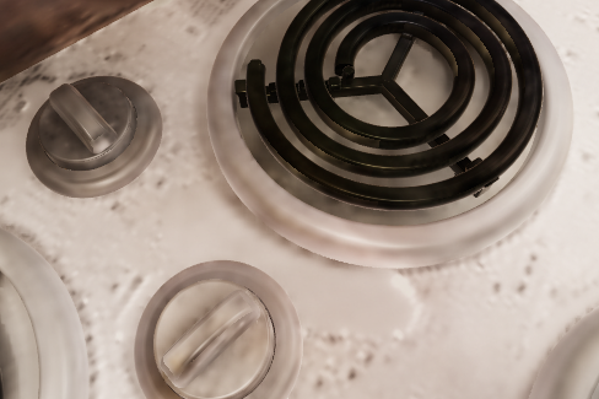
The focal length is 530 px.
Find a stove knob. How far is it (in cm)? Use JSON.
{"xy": [211, 360], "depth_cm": 15.6}
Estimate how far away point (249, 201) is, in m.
0.18
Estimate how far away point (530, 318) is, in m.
0.17
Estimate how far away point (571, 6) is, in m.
0.22
